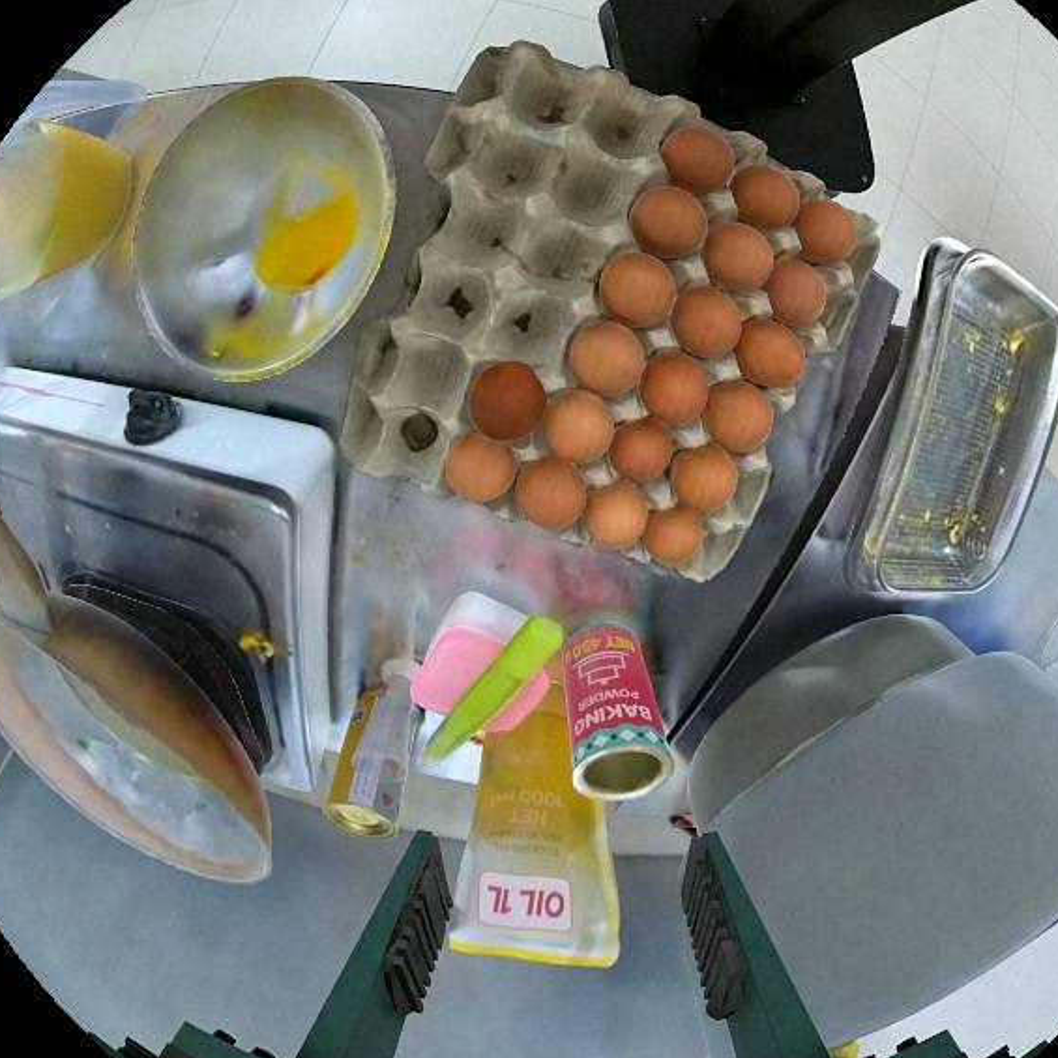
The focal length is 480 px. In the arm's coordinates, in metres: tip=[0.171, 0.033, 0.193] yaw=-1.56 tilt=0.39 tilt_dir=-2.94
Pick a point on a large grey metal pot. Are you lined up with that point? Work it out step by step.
Large grey metal pot: pixel (907, 781)
Spot straight below the gripper: (541, 511)
Error right in the picture ~ 0.225 m
Error up in the picture ~ -0.124 m
Picture right, in the arm's axes = (cos(yaw), sin(yaw)) = (cos(-1.56), sin(-1.56)) = (0.011, -1.000)
Picture up, in the arm's axes = (-sin(yaw), cos(yaw)) = (1.000, 0.011)
Move = error right * picture right + error up * picture up = 0.225 * (0.011, -1.000) + (-0.124) * (1.000, 0.011) = (-0.122, -0.226) m
New position = tip + move = (0.171, 0.033) + (-0.122, -0.226) = (0.049, -0.193) m
Distance to move = sqrt((-0.122)**2 + (-0.226)**2) = 0.257 m
Lined up (within 0.02 m)? 0.257 >= 0.02, so no
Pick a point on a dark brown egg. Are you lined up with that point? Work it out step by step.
Dark brown egg: pixel (517, 394)
Spot straight below the gripper: (541, 511)
Error right in the picture ~ -0.012 m
Error up in the picture ~ 0.074 m
Picture right, in the arm's axes = (cos(yaw), sin(yaw)) = (cos(-1.56), sin(-1.56)) = (0.011, -1.000)
Picture up, in the arm's axes = (-sin(yaw), cos(yaw)) = (1.000, 0.011)
Move = error right * picture right + error up * picture up = -0.012 * (0.011, -1.000) + 0.074 * (1.000, 0.011) = (0.074, 0.013) m
New position = tip + move = (0.171, 0.033) + (0.074, 0.013) = (0.245, 0.046) m
Distance to move = sqrt(0.074**2 + 0.013**2) = 0.075 m
Lined up (within 0.02 m)? 0.075 >= 0.02, so no
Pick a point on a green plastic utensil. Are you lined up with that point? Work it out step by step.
Green plastic utensil: pixel (519, 669)
Spot straight below the gripper: (541, 511)
Error right in the picture ~ -0.021 m
Error up in the picture ~ -0.114 m
Picture right, in the arm's axes = (cos(yaw), sin(yaw)) = (cos(-1.56), sin(-1.56)) = (0.011, -1.000)
Picture up, in the arm's axes = (-sin(yaw), cos(yaw)) = (1.000, 0.011)
Move = error right * picture right + error up * picture up = -0.021 * (0.011, -1.000) + (-0.114) * (1.000, 0.011) = (-0.114, 0.020) m
New position = tip + move = (0.171, 0.033) + (-0.114, 0.020) = (0.057, 0.053) m
Distance to move = sqrt((-0.114)**2 + 0.020**2) = 0.116 m
Lined up (within 0.02 m)? 0.116 >= 0.02, so no
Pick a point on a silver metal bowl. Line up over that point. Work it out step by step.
Silver metal bowl: pixel (244, 257)
Spot straight below the gripper: (541, 511)
Error right in the picture ~ -0.208 m
Error up in the picture ~ 0.187 m
Picture right, in the arm's axes = (cos(yaw), sin(yaw)) = (cos(-1.56), sin(-1.56)) = (0.011, -1.000)
Picture up, in the arm's axes = (-sin(yaw), cos(yaw)) = (1.000, 0.011)
Move = error right * picture right + error up * picture up = -0.208 * (0.011, -1.000) + 0.187 * (1.000, 0.011) = (0.185, 0.210) m
New position = tip + move = (0.171, 0.033) + (0.185, 0.210) = (0.356, 0.243) m
Distance to move = sqrt(0.185**2 + 0.210**2) = 0.280 m
Already lined up (within 0.02 m)? 0.280 >= 0.02, so no
